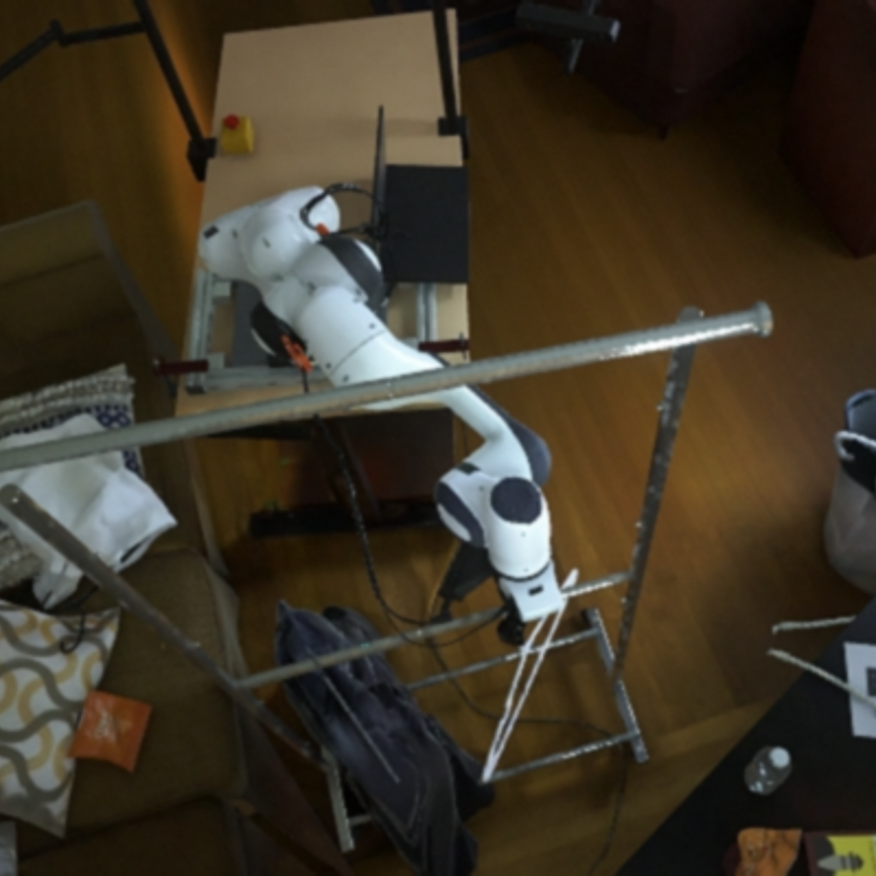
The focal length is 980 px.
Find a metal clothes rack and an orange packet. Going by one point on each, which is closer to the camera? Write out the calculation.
Metal clothes rack: pixel (134, 434), depth ~ 96.7 cm
Orange packet: pixel (112, 719), depth ~ 199.0 cm
Comparison: 96.7 < 199.0
Answer: metal clothes rack
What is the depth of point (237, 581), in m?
2.651
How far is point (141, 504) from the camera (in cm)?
209.7
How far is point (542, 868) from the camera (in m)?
2.231
